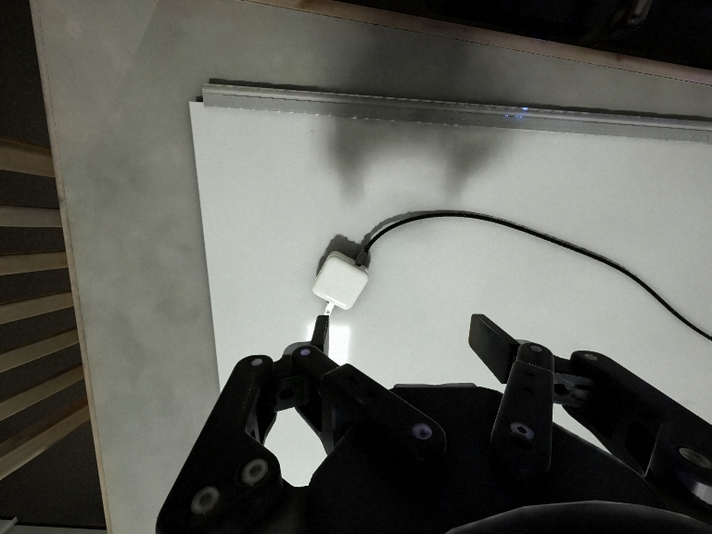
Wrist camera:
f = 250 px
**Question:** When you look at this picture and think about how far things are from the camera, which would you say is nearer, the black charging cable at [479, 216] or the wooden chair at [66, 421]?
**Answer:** The black charging cable is nearer.

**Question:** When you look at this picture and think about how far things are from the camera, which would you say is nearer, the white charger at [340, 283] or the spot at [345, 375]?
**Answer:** The spot at [345, 375] is nearer.

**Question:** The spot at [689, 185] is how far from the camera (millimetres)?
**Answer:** That's 249 mm.

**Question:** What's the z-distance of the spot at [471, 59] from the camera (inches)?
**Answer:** 8.9 in from the camera.

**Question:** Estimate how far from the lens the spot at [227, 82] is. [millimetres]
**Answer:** 226 mm or so.

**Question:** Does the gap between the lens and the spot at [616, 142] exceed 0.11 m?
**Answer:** Yes.

